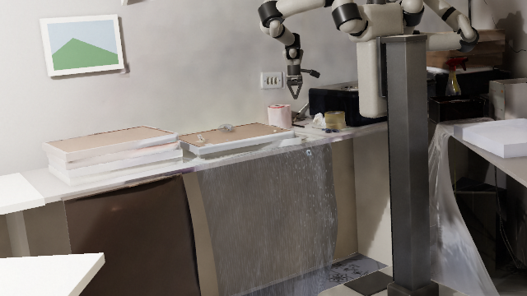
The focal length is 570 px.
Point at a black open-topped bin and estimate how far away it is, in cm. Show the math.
Pixel: (439, 116)
Edge pixels: (429, 110), (484, 106)
Size in the image = √((484 − 429)² + (110 − 106)²) = 55 px
True size ≈ 25.8 cm
Depth = focal length × true size ÷ size in the image = 570 × 25.8 ÷ 55 = 267.4 cm
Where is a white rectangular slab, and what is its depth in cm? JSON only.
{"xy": [515, 143], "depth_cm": 187.3}
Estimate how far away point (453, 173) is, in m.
3.62
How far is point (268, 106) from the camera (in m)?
2.74
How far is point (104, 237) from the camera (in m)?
1.91
